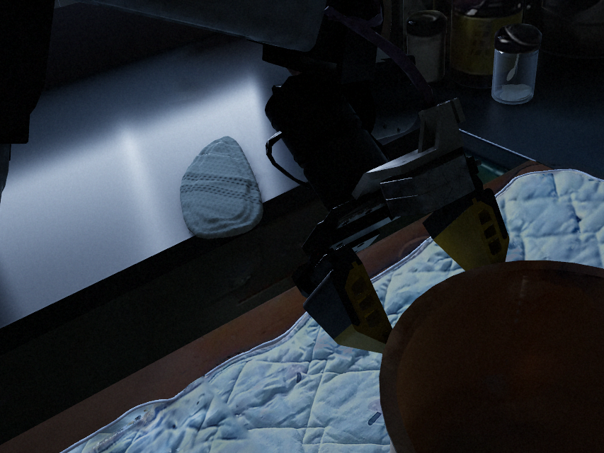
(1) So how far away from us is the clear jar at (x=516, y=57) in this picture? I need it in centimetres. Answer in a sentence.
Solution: The z-distance from the camera to the clear jar at (x=516, y=57) is 98.3 cm.
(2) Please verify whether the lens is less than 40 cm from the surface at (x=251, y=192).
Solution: No
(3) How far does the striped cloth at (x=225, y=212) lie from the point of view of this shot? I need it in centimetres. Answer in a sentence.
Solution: In this image, the depth of the striped cloth at (x=225, y=212) is roughly 83.7 cm.
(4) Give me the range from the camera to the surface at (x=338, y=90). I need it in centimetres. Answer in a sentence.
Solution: The camera is separated from the surface at (x=338, y=90) by 47.0 cm.
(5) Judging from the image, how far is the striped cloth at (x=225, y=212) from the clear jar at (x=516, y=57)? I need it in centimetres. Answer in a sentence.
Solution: Measured in 3D, the distance from the striped cloth at (x=225, y=212) to the clear jar at (x=516, y=57) is 51.7 cm.
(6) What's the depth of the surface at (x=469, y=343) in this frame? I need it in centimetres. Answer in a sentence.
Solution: From the lens, the surface at (x=469, y=343) is about 48.0 cm away.
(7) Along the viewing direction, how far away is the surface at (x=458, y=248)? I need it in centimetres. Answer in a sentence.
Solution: The scene depth at the surface at (x=458, y=248) is 47.7 cm.
